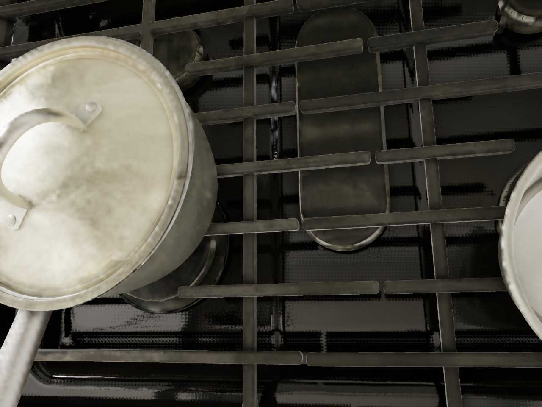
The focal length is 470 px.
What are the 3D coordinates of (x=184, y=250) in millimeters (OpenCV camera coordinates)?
(-63, 34, 344)

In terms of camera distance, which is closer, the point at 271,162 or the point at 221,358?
the point at 221,358

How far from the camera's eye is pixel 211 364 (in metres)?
0.426

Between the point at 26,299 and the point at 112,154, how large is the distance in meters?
0.108

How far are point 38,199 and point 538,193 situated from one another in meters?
0.340

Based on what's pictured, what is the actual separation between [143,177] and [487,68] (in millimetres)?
326

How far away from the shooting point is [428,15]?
17.96 inches

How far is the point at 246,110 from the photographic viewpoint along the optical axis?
406 mm

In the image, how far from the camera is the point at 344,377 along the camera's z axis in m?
0.379

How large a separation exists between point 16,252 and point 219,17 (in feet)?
0.880

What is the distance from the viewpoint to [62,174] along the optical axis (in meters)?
0.308

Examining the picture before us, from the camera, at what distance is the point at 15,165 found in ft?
1.050

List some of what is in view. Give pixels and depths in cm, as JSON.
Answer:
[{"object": "pot", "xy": [198, 197], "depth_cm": 32.5}, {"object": "grate", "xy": [278, 58], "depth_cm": 41.0}, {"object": "metal cookware", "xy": [107, 132], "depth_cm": 31.1}]

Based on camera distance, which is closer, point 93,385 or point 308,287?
point 308,287

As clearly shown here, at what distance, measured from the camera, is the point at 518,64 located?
42.4 centimetres

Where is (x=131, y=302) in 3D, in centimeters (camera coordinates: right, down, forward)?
(-13.4, 9.6, 45.1)

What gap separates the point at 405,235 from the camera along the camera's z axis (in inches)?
16.06

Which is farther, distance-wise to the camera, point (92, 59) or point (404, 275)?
point (404, 275)
